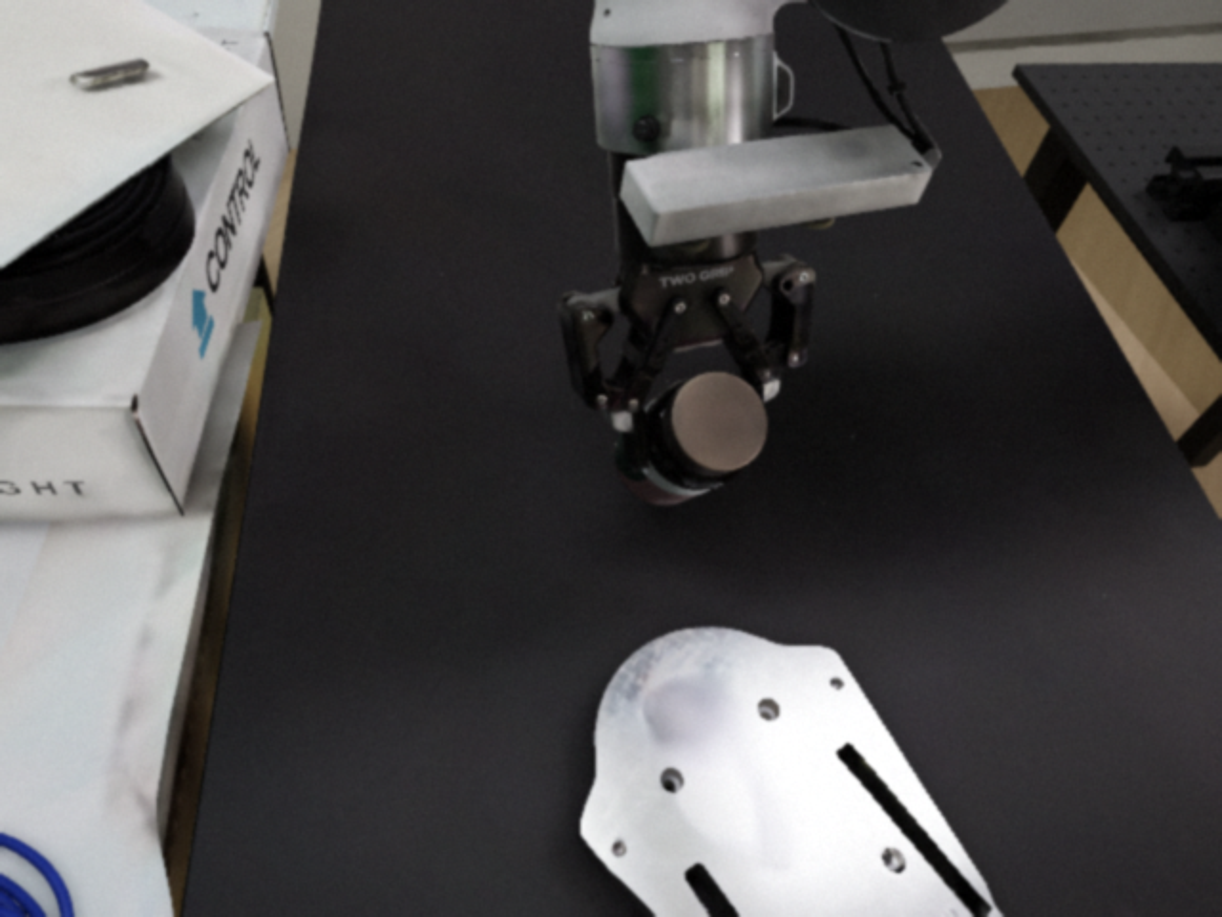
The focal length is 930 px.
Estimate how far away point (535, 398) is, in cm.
69.1
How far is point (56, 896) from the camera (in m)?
0.482
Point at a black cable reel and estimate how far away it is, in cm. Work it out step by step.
Location: (62, 277)
Edges: (68, 223), (125, 307)
Size in the image = √((125 - 68)² + (307 - 223)²) = 102 px
Physical size ≈ 5.9 cm
Distance from the camera = focal length × physical size / size in the image = 930 × 5.9 / 102 = 53.8 cm
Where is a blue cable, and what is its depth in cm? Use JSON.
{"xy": [25, 851], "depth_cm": 49.5}
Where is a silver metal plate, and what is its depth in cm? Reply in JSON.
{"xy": [724, 772], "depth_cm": 51.4}
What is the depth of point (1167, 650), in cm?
61.4
